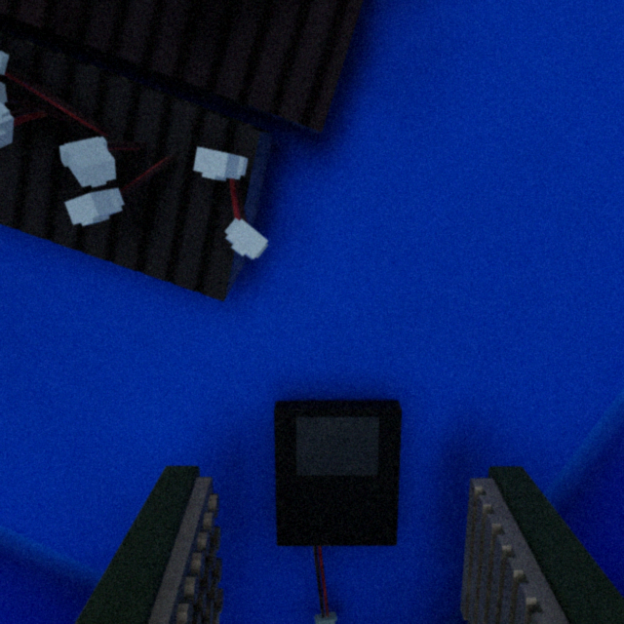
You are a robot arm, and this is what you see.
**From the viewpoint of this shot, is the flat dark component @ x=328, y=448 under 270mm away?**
Yes

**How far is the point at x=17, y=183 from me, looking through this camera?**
85mm

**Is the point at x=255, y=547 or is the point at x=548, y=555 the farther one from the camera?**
The point at x=255, y=547

